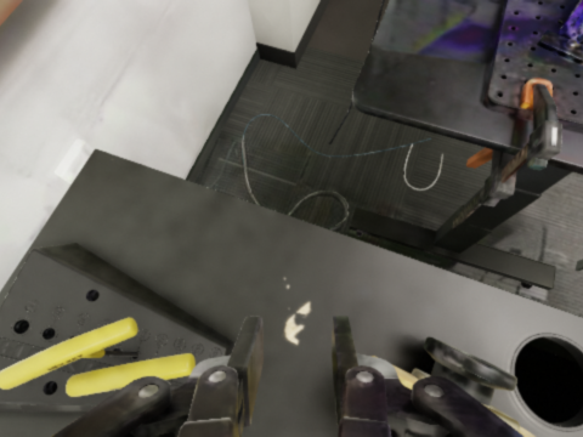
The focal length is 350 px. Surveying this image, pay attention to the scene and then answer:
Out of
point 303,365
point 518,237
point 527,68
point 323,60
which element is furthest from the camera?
point 323,60

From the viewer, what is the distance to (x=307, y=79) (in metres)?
1.346

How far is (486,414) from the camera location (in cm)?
8.5

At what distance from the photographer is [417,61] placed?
408 mm

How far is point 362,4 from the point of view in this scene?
1.464 metres

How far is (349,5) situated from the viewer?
4.812 ft

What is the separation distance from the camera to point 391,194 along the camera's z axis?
3.782 ft

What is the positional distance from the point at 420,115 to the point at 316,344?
270mm

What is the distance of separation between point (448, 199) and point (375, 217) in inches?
11.51

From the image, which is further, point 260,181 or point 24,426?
point 260,181

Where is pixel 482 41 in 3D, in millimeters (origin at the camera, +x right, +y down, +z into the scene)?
(234, -216, 410)

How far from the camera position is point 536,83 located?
1.180 ft

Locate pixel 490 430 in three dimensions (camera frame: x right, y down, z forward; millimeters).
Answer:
(48, 51, 80)

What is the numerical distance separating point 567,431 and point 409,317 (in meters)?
0.154

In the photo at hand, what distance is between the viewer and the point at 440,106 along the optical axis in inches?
15.13

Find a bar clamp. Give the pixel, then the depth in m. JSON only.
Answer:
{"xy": [541, 136], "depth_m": 0.318}

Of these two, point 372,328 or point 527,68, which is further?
point 527,68

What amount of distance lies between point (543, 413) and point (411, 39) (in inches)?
18.66
